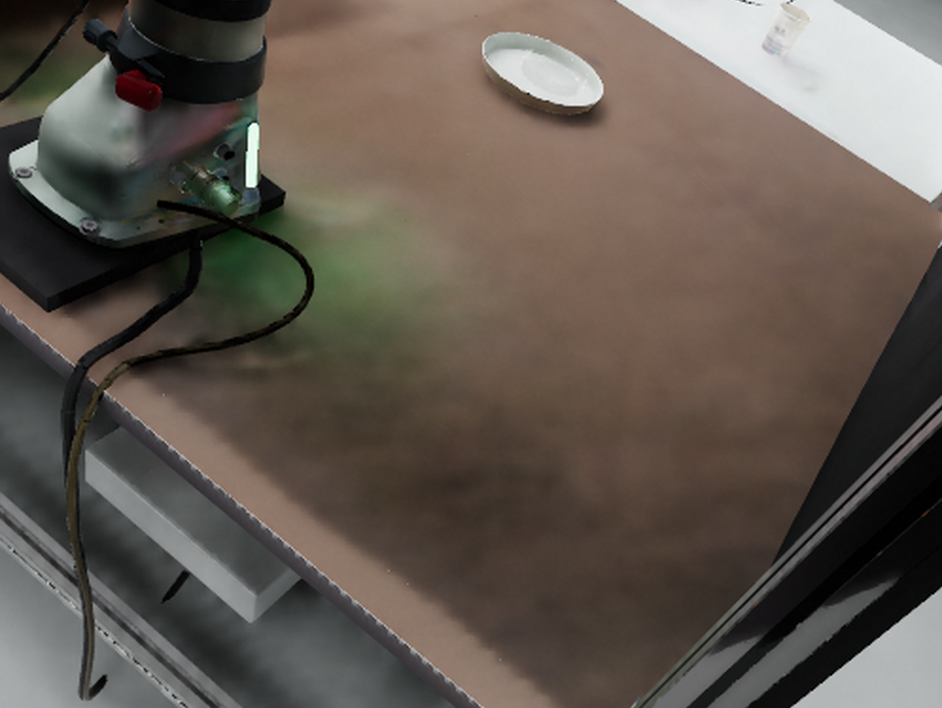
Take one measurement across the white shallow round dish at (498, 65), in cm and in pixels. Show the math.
Physical span ≈ 18.2 cm
Edges: (482, 45), (596, 102)
Apparent span = sqrt((596 - 482)^2 + (102 - 45)^2) = 127 px
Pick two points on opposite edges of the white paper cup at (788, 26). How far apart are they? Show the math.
Physical span ≈ 10.0 cm
Edges: (775, 56), (797, 7)
Apparent span = sqrt((797 - 775)^2 + (56 - 7)^2) = 54 px
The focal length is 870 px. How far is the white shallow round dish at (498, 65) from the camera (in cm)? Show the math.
Depth = focal length * physical span / apparent span = 870 * 18.2 / 127 = 124.7 cm
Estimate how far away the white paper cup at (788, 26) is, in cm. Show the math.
Depth = focal length * physical span / apparent span = 870 * 10.0 / 54 = 161.1 cm
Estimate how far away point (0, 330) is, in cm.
153.7
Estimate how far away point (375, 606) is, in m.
0.634
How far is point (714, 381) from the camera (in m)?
0.944
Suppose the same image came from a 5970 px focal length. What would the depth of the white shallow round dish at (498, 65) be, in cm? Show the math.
Depth = focal length * physical span / apparent span = 5970 * 18.2 / 127 = 855.5 cm
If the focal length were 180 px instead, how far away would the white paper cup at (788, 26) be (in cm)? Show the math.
Depth = focal length * physical span / apparent span = 180 * 10.0 / 54 = 33.3 cm
